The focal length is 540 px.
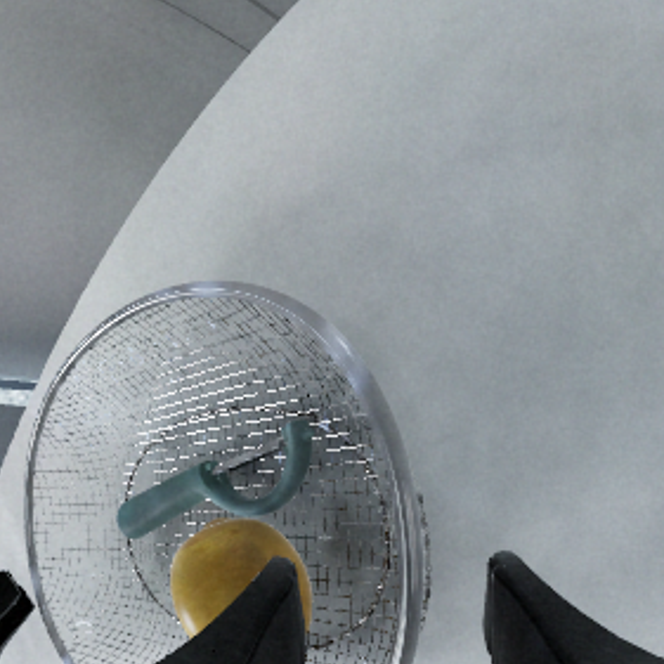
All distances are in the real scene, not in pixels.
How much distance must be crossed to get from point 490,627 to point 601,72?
0.699 feet

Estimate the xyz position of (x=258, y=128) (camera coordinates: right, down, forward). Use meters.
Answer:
(-0.047, -0.131, 0.329)

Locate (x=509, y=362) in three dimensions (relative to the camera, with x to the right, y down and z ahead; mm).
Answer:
(66, 10, 193)

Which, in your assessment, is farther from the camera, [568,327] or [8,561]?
[8,561]

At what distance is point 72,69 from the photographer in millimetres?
667

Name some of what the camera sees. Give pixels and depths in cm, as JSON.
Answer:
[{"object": "silver wire mesh basket", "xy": [409, 639], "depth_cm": 12.3}, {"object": "green peeler", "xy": [164, 509], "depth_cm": 26.5}]

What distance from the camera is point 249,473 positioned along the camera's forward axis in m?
0.270

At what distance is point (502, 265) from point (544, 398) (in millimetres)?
55

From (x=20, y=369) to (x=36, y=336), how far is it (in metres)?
0.105

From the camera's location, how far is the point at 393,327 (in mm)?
230

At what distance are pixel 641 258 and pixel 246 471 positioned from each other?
211mm

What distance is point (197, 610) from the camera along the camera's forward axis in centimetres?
17.5

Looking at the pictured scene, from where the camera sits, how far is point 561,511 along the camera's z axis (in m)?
0.167

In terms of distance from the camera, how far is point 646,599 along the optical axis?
0.139 meters

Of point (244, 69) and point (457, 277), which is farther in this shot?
point (244, 69)

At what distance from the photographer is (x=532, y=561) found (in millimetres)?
169

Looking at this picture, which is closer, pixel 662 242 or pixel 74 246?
pixel 662 242

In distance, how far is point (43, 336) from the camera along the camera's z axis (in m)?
1.017
